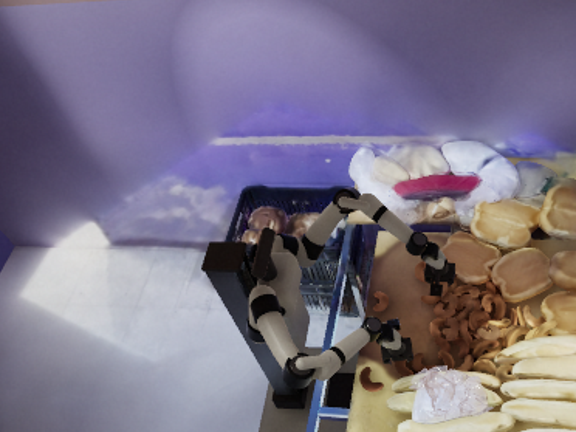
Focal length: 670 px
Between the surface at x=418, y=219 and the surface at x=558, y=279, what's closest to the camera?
The surface at x=558, y=279
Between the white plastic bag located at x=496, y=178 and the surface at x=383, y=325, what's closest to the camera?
The surface at x=383, y=325
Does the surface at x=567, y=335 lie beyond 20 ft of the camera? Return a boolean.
False
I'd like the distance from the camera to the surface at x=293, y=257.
7.4 ft
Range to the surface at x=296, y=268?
7.4 ft
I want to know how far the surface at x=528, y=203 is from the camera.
8.4 ft
